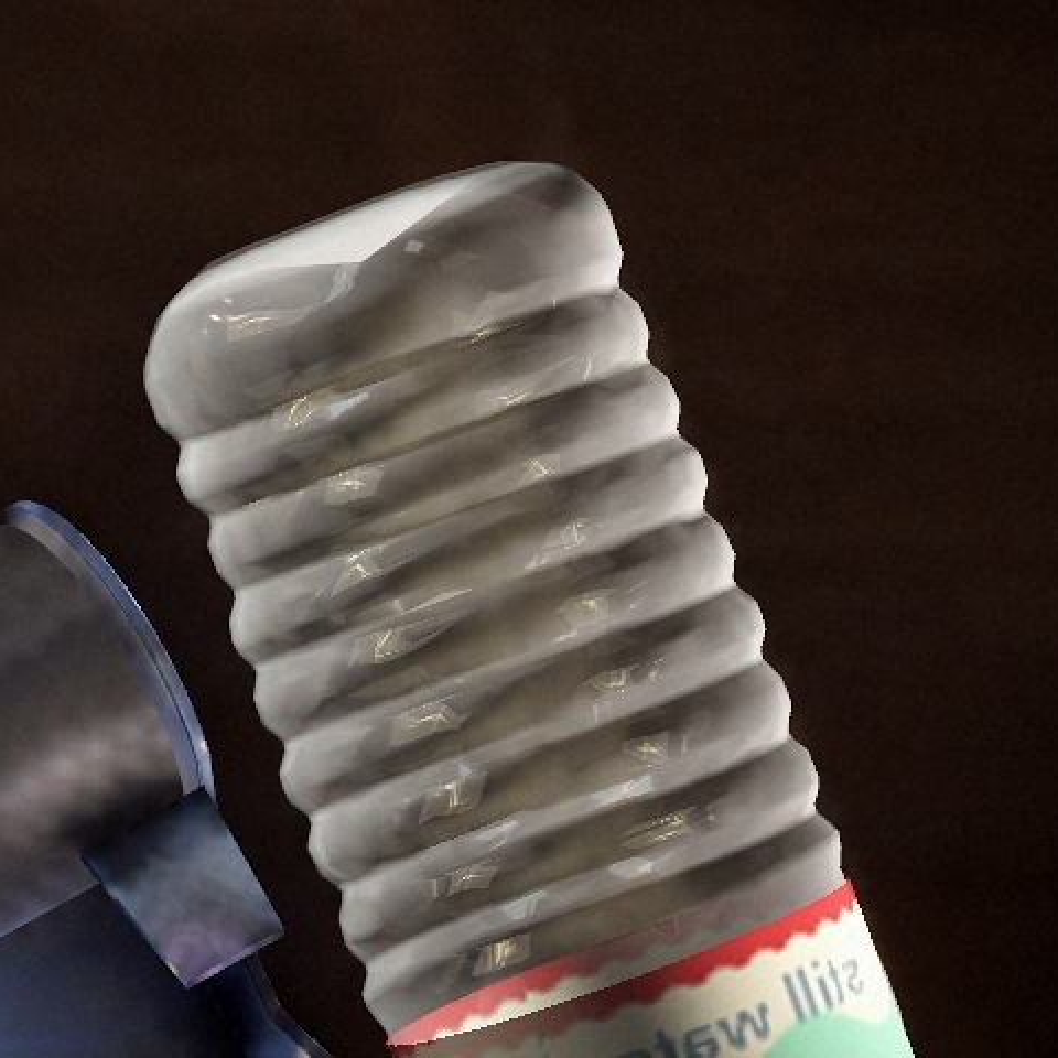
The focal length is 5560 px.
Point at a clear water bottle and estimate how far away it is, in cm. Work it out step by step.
Pixel: (433, 622)
Opposite edges: (284, 753), (744, 591)
Size in the image = sqrt((744 - 284)^2 + (753 - 591)^2) = 488 px
Physical size ≈ 6.0 cm
Depth = focal length * physical size / size in the image = 5560 * 6.0 / 488 = 68.4 cm
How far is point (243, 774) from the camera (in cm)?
72.0
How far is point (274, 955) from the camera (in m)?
0.718
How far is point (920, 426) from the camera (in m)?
0.757
